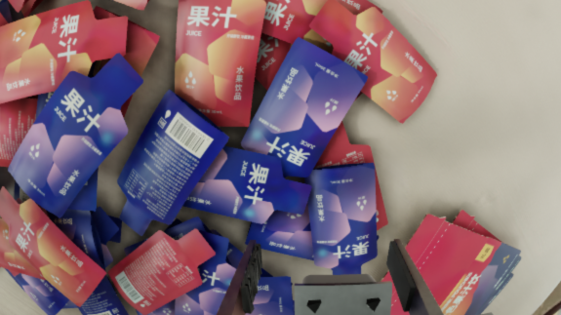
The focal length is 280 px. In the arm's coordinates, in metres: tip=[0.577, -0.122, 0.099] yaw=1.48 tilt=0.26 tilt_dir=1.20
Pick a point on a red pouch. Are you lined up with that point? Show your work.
Red pouch: pixel (201, 81)
Spot straight below the gripper: (299, 199)
Error right in the picture ≈ -0.074 m
Error up in the picture ≈ 0.108 m
Picture right, in the arm's axes = (cos(yaw), sin(yaw)) = (cos(1.48), sin(1.48)) = (0.091, 0.996)
Picture up, in the arm's axes = (-sin(yaw), cos(yaw)) = (-0.996, 0.091)
Move = error right · picture right + error up · picture up = -0.074 · (0.091, 0.996) + 0.108 · (-0.996, 0.091) = (-0.114, -0.064) m
New position = tip + move = (0.577, -0.122) + (-0.114, -0.064) = (0.463, -0.186) m
Distance to move = √((-0.114)² + (-0.064)²) = 0.131 m
Lined up (within 0.02 m)? 0.131 ≥ 0.02, so no
